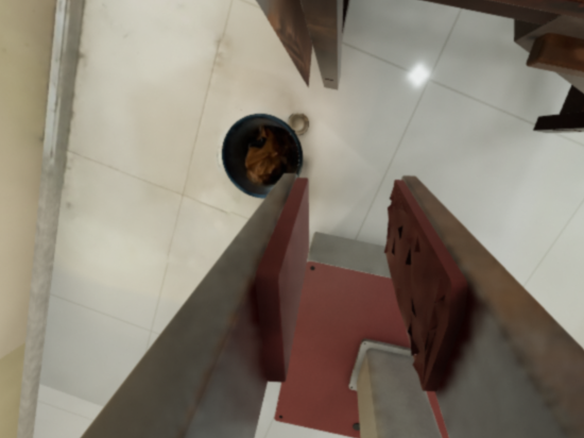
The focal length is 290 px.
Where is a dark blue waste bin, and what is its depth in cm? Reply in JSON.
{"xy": [248, 149], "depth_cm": 88.5}
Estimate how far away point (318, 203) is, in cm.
104.3
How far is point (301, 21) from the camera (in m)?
0.650
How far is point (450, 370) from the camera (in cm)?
4.0
